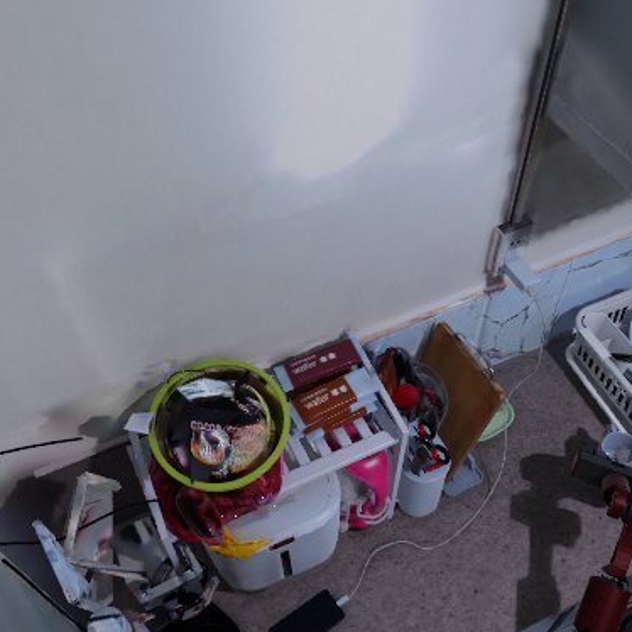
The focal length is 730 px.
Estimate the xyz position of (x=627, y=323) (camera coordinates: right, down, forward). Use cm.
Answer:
(76.6, 2.4, 182.5)

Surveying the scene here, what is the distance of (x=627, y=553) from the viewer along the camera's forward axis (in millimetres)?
1262

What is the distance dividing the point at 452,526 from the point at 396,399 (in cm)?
37.0

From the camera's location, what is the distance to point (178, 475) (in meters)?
1.181

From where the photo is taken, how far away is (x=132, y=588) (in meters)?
1.339

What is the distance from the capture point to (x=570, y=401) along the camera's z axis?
5.757 ft

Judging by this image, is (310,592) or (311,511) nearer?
(311,511)

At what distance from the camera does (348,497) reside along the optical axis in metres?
1.470

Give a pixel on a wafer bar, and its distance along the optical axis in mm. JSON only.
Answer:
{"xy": [316, 360], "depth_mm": 1383}

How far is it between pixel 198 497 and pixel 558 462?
874 millimetres

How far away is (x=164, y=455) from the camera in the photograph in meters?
1.240

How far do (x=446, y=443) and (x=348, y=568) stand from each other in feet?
1.120

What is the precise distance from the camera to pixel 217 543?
1.200m

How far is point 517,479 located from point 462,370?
13.18 inches

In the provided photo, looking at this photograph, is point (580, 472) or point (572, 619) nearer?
point (580, 472)

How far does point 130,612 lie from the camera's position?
4.827 ft

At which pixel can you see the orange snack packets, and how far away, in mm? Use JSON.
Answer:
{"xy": [340, 391], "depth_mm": 1312}

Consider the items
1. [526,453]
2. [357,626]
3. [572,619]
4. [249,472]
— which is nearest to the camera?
[249,472]

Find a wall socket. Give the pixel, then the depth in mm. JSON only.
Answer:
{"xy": [512, 235], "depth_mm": 1440}

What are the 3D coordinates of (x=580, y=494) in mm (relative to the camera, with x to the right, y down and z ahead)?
(584, 397, 1601)
